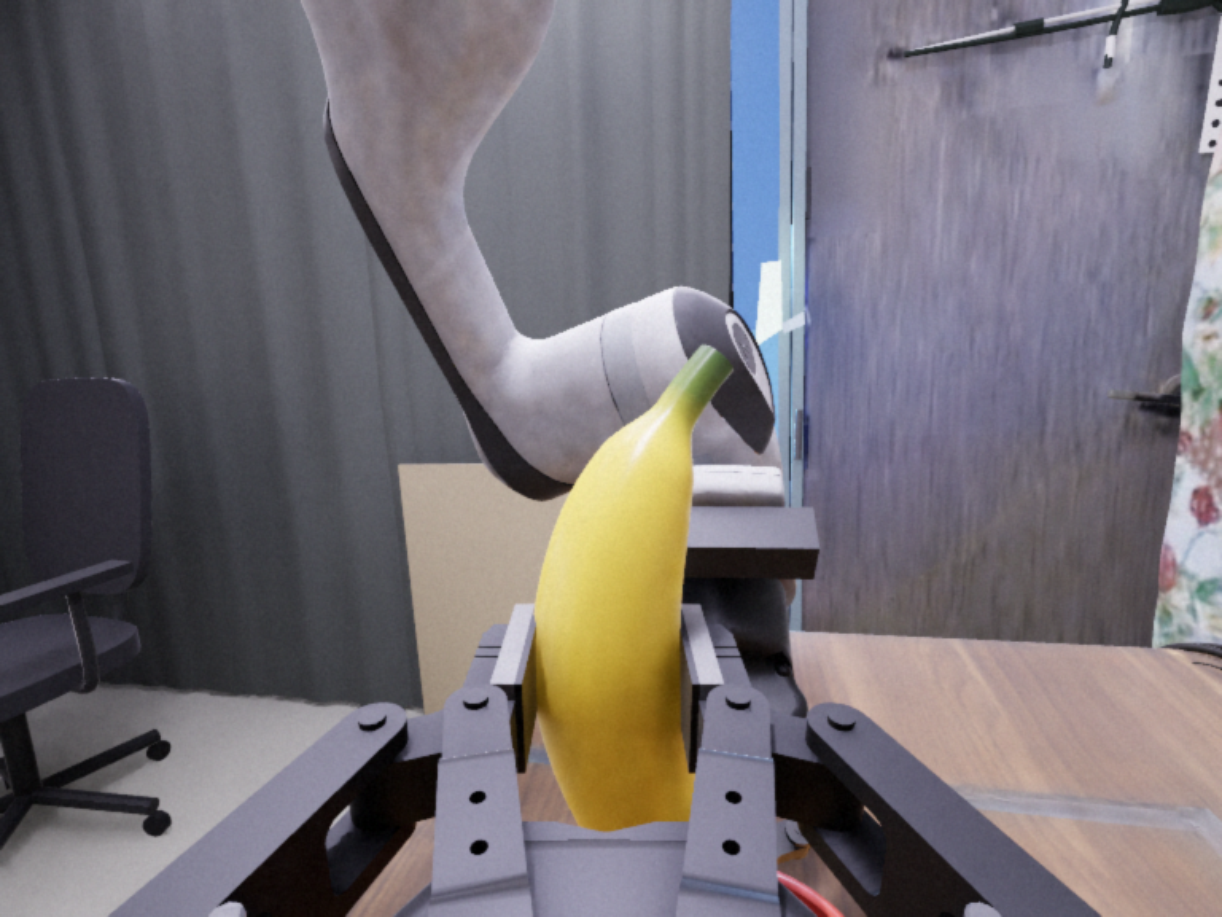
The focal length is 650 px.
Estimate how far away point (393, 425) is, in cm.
190.1
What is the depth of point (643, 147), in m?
1.62
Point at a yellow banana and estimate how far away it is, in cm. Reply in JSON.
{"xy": [608, 656], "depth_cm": 14.2}
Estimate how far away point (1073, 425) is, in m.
1.60
